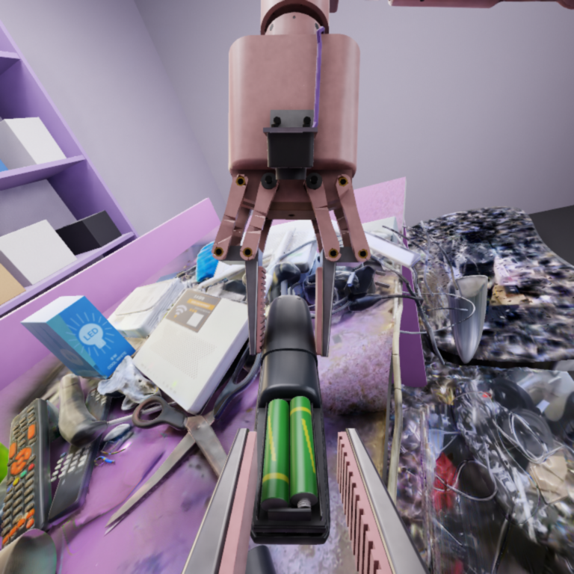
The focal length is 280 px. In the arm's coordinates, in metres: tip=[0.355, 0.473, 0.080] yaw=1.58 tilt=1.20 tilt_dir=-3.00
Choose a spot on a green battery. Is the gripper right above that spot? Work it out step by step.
Green battery: pixel (277, 424)
Spot straight below the gripper: (303, 467)
Error right in the picture ~ -0.010 m
Error up in the picture ~ 0.019 m
Picture right, in the arm's axes = (cos(yaw), sin(yaw)) = (cos(1.58), sin(1.58)) = (-0.009, 1.000)
Picture up, in the arm's axes = (-sin(yaw), cos(yaw)) = (-1.000, -0.009)
Move = error right * picture right + error up * picture up = -0.010 * (-0.009, 1.000) + 0.019 * (-1.000, -0.009) = (-0.019, -0.010) m
Goal = tip + move = (0.355, 0.473) + (-0.019, -0.010) = (0.336, 0.463) m
Distance to move = sqrt((-0.019)**2 + (-0.010)**2) = 0.021 m
Lined up (within 0.02 m)? 0.021 >= 0.02, so no
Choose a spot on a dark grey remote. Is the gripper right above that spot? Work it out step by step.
Dark grey remote: pixel (25, 514)
Spot straight below the gripper: (303, 467)
Error right in the picture ~ -0.332 m
Error up in the picture ~ 0.071 m (measured parallel to the ground, though from here the point appears below the landing spot)
Picture right, in the arm's axes = (cos(yaw), sin(yaw)) = (cos(1.58), sin(1.58)) = (-0.009, 1.000)
Picture up, in the arm's axes = (-sin(yaw), cos(yaw)) = (-1.000, -0.009)
Move = error right * picture right + error up * picture up = -0.332 * (-0.009, 1.000) + 0.071 * (-1.000, -0.009) = (-0.068, -0.333) m
Goal = tip + move = (0.355, 0.473) + (-0.068, -0.333) = (0.287, 0.140) m
Distance to move = sqrt((-0.068)**2 + (-0.333)**2) = 0.340 m
Lined up (within 0.02 m)? 0.340 >= 0.02, so no
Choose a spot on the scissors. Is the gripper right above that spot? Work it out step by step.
Scissors: pixel (207, 438)
Spot straight below the gripper: (303, 467)
Error right in the picture ~ -0.142 m
Error up in the picture ~ 0.116 m
Picture right, in the arm's axes = (cos(yaw), sin(yaw)) = (cos(1.58), sin(1.58)) = (-0.009, 1.000)
Picture up, in the arm's axes = (-sin(yaw), cos(yaw)) = (-1.000, -0.009)
Move = error right * picture right + error up * picture up = -0.142 * (-0.009, 1.000) + 0.116 * (-1.000, -0.009) = (-0.115, -0.143) m
Goal = tip + move = (0.355, 0.473) + (-0.115, -0.143) = (0.240, 0.330) m
Distance to move = sqrt((-0.115)**2 + (-0.143)**2) = 0.184 m
Lined up (within 0.02 m)? 0.184 >= 0.02, so no
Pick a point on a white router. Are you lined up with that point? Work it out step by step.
White router: pixel (185, 331)
Spot straight below the gripper: (303, 467)
Error right in the picture ~ -0.184 m
Error up in the picture ~ 0.248 m
Picture right, in the arm's axes = (cos(yaw), sin(yaw)) = (cos(1.58), sin(1.58)) = (-0.009, 1.000)
Picture up, in the arm's axes = (-sin(yaw), cos(yaw)) = (-1.000, -0.009)
Move = error right * picture right + error up * picture up = -0.184 * (-0.009, 1.000) + 0.248 * (-1.000, -0.009) = (-0.246, -0.186) m
Goal = tip + move = (0.355, 0.473) + (-0.246, -0.186) = (0.109, 0.287) m
Distance to move = sqrt((-0.246)**2 + (-0.186)**2) = 0.308 m
Lined up (within 0.02 m)? 0.308 >= 0.02, so no
